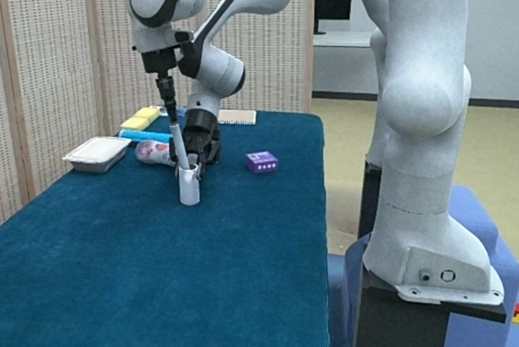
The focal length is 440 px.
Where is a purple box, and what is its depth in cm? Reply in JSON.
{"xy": [258, 159], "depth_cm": 123.1}
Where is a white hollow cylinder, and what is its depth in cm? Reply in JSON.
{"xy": [189, 191], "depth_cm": 104.2}
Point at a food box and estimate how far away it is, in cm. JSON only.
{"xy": [90, 167], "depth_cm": 122.5}
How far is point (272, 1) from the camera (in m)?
1.036
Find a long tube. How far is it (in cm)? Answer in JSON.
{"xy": [175, 135], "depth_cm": 101.7}
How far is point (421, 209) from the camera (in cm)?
71.2
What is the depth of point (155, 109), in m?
1.722
